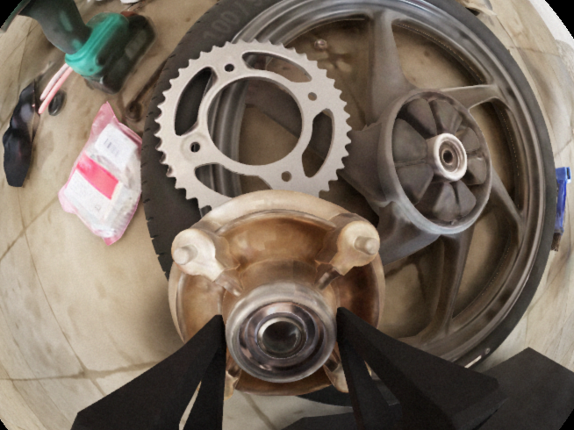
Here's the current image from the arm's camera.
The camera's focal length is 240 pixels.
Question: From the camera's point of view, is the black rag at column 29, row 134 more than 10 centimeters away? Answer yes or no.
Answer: Yes

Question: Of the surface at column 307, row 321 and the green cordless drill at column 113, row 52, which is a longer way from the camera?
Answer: The green cordless drill at column 113, row 52

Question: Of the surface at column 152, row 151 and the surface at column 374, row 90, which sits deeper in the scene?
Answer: The surface at column 374, row 90

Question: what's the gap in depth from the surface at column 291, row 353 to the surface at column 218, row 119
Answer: 9.9 centimeters

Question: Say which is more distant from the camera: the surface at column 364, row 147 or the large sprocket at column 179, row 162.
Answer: The surface at column 364, row 147

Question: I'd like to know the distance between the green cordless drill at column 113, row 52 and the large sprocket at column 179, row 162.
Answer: 21.1 centimeters

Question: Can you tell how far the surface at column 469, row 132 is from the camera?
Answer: 19.8 centimeters

